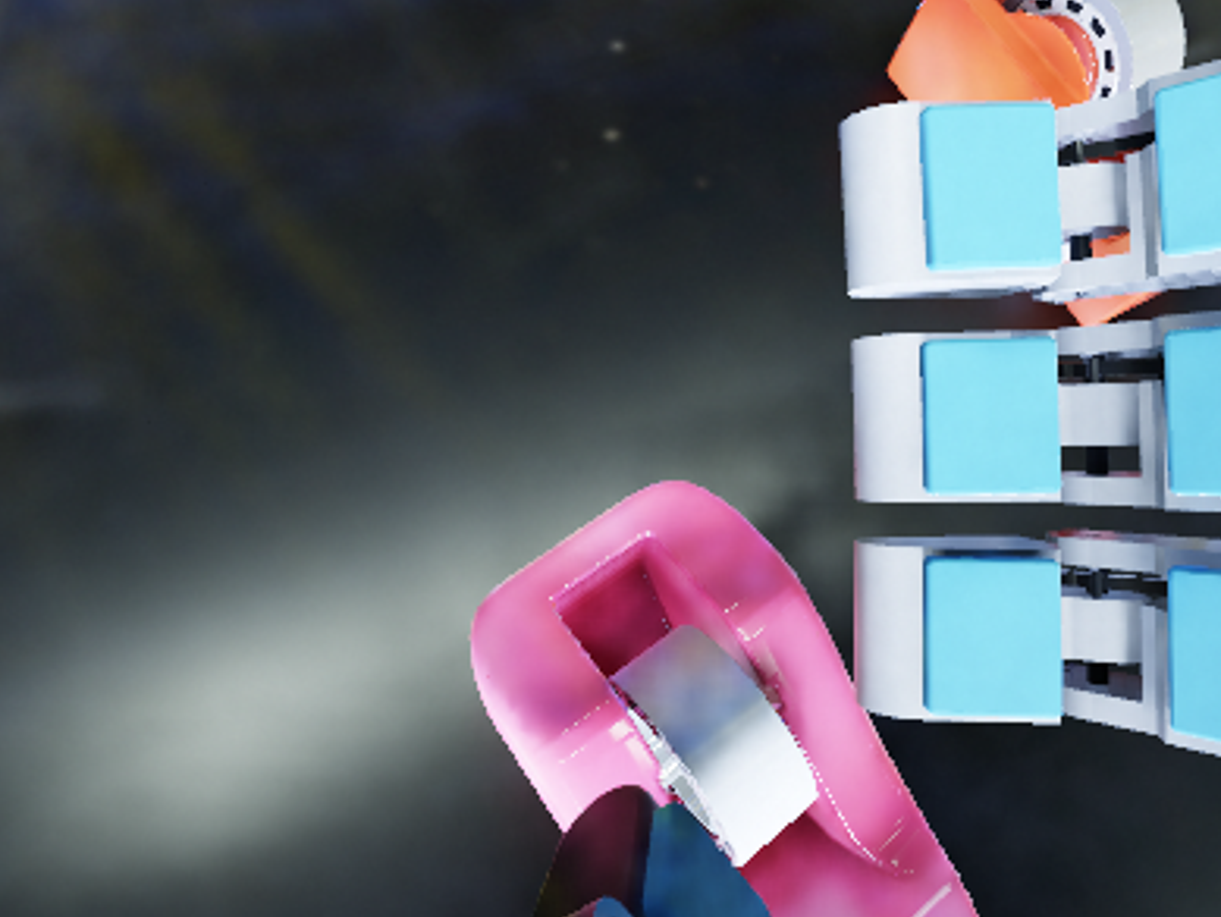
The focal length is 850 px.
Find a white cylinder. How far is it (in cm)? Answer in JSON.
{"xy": [720, 761], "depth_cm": 12.6}
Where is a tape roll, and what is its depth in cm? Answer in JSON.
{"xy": [1131, 51], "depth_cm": 18.7}
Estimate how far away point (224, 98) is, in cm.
21.6
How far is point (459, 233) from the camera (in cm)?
20.9
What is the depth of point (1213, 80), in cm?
10.7
